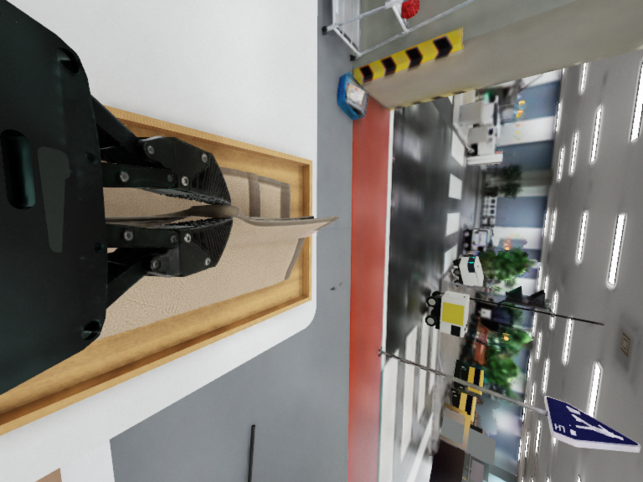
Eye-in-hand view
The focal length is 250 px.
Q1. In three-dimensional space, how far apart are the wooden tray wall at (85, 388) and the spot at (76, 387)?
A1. My estimate is 0.9 cm.

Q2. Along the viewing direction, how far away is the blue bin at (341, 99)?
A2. Around 187.3 cm.

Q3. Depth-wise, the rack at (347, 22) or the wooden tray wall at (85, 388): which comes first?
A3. The wooden tray wall is the nearer one.

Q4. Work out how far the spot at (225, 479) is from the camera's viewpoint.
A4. Depth: 132.6 cm.

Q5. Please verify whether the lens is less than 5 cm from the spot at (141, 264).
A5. no

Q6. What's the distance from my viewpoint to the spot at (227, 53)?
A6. 32.8 cm from the camera.

